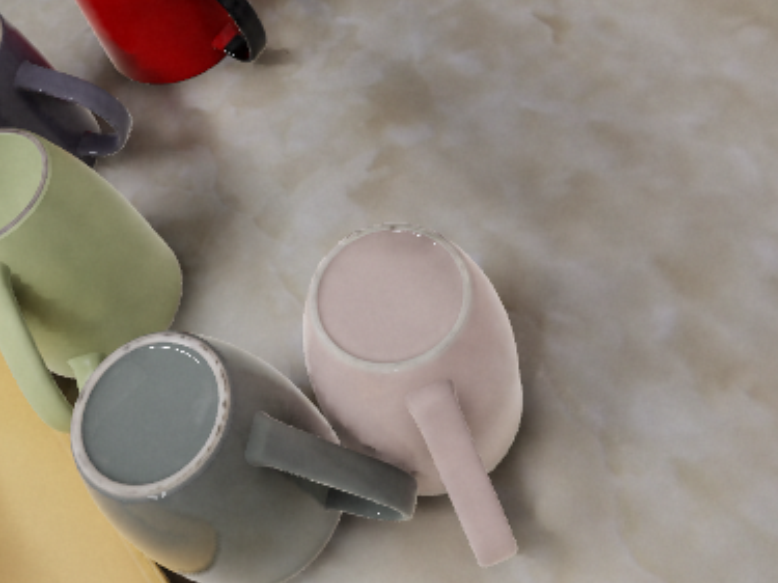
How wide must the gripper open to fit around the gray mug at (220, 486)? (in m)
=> 0.073 m
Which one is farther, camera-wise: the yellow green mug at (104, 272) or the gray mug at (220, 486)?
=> the yellow green mug
